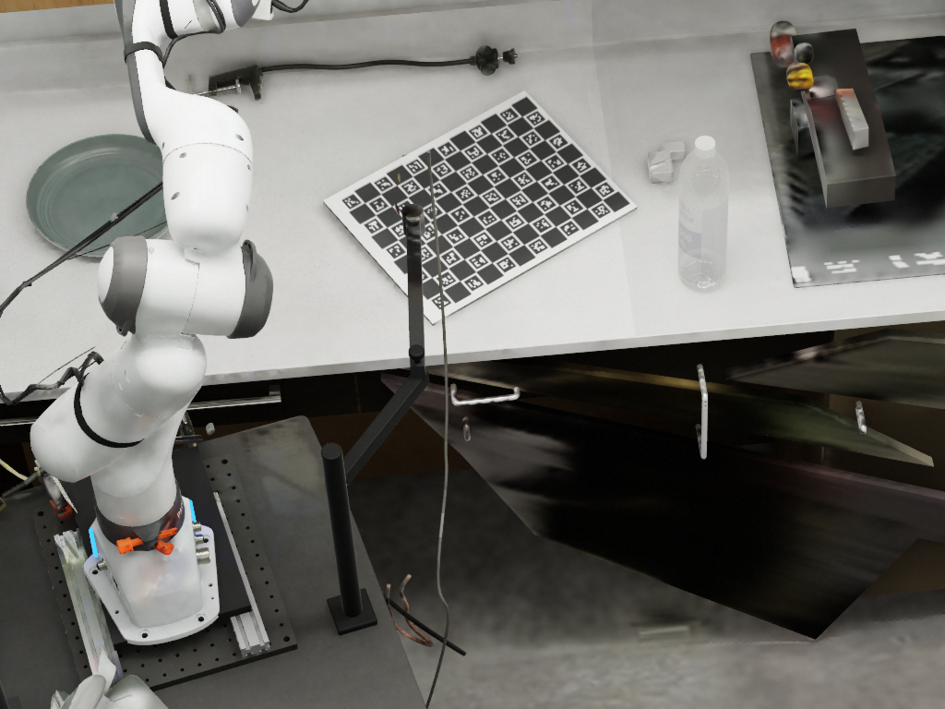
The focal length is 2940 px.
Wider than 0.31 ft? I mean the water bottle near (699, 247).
Nope
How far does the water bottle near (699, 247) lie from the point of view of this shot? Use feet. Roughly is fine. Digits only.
14
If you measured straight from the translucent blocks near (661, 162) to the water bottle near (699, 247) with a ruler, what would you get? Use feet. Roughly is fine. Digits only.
1
